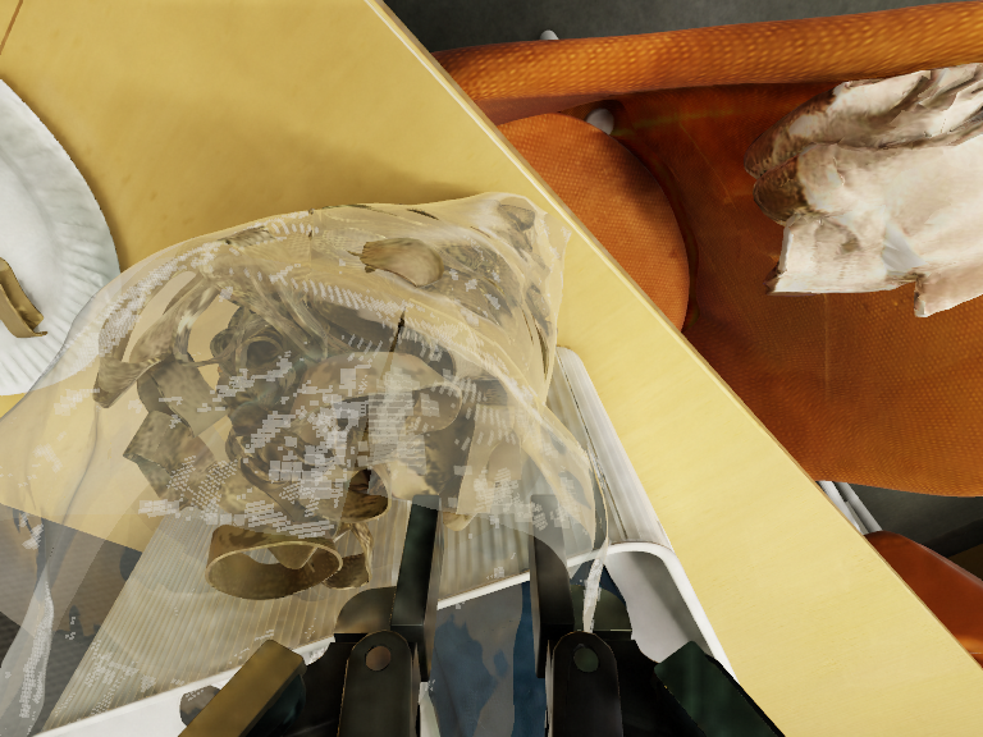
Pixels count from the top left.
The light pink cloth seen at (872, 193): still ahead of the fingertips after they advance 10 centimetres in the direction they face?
Yes.
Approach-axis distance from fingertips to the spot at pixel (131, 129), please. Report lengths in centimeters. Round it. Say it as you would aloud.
Seventeen centimetres.
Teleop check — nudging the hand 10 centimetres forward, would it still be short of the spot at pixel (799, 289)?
Yes.
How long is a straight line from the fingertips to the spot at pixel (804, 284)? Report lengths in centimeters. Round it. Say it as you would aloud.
Thirty-nine centimetres.
